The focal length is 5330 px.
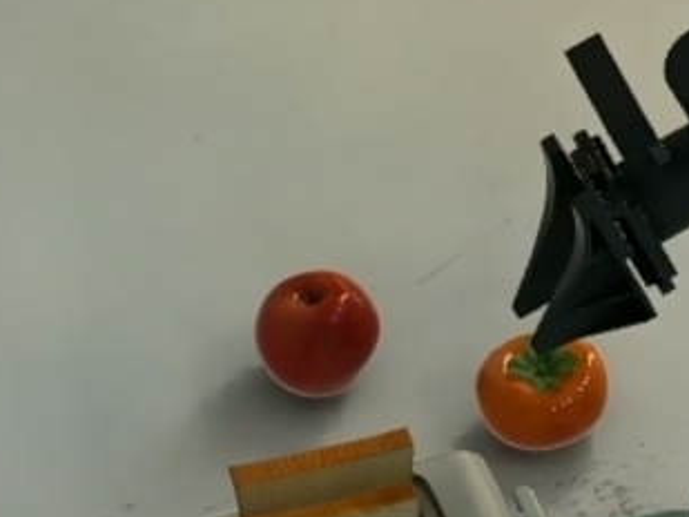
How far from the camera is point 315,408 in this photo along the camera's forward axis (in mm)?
3554

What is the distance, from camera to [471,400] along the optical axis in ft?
11.641

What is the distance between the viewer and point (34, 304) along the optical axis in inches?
143.45

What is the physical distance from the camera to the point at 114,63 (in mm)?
3805

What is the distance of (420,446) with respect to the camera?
3.522 meters

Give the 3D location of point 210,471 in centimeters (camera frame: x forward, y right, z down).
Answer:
(352.3, -8.8, 14.1)

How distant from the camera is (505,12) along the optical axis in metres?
3.809

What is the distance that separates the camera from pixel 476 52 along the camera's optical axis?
12.409ft

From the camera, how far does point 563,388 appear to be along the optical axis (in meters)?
3.473

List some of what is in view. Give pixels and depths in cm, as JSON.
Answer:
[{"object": "red apple", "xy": [319, 355], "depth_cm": 351.3}, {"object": "orange persimmon", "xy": [527, 400], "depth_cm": 346.8}]

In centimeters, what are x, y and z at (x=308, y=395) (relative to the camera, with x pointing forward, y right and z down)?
(354.8, -2.4, 9.1)
